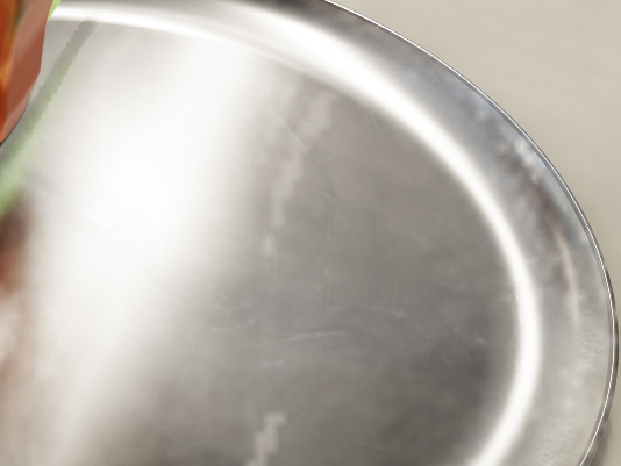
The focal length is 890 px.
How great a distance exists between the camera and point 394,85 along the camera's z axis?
0.315m

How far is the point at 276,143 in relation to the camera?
0.929 ft

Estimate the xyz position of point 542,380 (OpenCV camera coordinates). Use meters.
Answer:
(0.057, 0.037, 0.227)

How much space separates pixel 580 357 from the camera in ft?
0.749

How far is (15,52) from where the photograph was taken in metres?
0.207

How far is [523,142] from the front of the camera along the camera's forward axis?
11.32 inches

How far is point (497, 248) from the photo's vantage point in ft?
0.877

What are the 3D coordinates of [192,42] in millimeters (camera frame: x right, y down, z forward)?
(-42, -65, 317)

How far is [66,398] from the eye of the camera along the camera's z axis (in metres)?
0.193

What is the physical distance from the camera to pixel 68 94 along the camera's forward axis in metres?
0.278

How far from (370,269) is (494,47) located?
0.150 metres

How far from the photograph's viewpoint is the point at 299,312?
0.230 m

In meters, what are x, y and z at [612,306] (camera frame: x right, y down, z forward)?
(0.076, 0.019, 0.235)
